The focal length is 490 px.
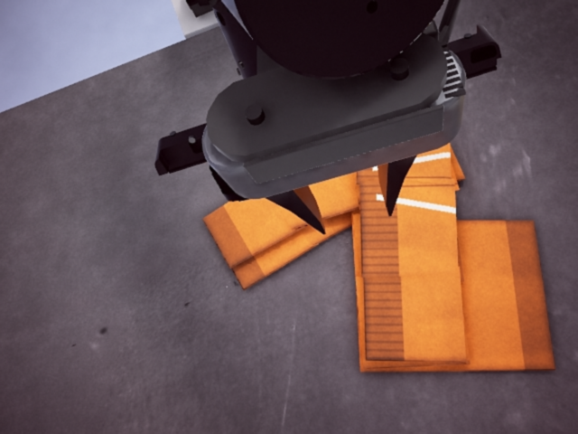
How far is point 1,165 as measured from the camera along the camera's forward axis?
53.2cm

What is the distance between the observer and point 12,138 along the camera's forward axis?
53.8cm

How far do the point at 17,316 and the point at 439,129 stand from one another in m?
0.482

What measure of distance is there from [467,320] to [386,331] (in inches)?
2.78

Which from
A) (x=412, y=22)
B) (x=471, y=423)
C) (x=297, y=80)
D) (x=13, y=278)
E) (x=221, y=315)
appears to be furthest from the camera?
(x=13, y=278)

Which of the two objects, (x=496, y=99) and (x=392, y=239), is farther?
(x=496, y=99)

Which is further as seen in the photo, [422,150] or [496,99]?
[496,99]

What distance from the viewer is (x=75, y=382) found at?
46.3cm

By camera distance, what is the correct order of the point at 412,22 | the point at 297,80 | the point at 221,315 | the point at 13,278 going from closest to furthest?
1. the point at 412,22
2. the point at 297,80
3. the point at 221,315
4. the point at 13,278

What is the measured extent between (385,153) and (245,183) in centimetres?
4.7

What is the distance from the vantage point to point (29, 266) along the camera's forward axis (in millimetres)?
499

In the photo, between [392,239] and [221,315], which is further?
[221,315]

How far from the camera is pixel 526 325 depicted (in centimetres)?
41.0

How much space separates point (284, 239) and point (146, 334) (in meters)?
0.160

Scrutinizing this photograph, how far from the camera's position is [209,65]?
52.2cm

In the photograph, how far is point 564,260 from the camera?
422 mm

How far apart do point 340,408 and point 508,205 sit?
0.235 metres

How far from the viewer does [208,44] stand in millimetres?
528

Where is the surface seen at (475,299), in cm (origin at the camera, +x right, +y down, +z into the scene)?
(16.1, 7.2, 42.0)

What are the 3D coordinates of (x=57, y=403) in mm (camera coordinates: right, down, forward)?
(-220, 177, 461)

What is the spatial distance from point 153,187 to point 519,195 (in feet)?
1.160

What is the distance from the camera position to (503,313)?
415mm

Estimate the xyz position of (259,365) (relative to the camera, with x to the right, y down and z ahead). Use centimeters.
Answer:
(-2.7, 13.5, 44.0)
